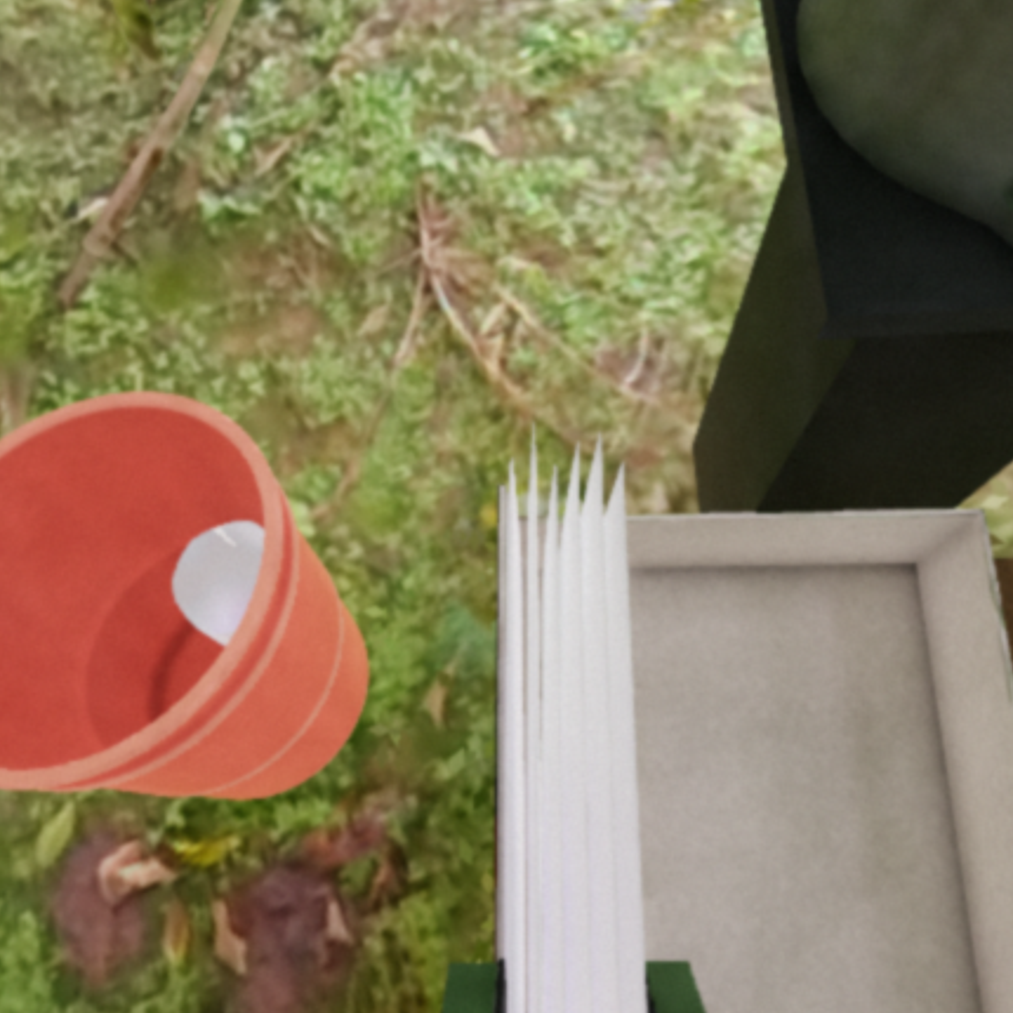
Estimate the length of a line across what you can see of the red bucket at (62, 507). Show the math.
Actual span ~ 27.6 cm
Opposite edges: (116, 788), (132, 391)
Span in the image = sqrt((132 - 116)**2 + (788 - 391)**2) = 397 px
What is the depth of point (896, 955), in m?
0.307
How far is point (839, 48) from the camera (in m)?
0.254
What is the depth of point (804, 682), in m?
0.338
